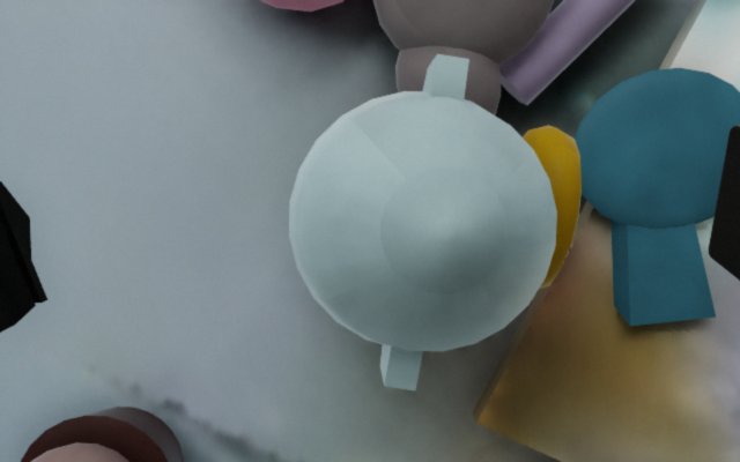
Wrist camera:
Alignment to the surface at [627, 401], two components please: lateral and vertical. Slide 5.3 cm right and 5.0 cm down.
does the gripper's pointing line pass within 4 cm of the surface at [653, 274] No.
Say whether the surface at [599, 21] is less than 3 cm from the pincer tips. No.
Given the gripper's current pointing direction, how far ahead of the fingertips is the surface at [627, 401]? Close to 2.1 cm.
how far ahead of the gripper tips is the surface at [653, 274] along its axis 2.8 cm in the pointing direction.
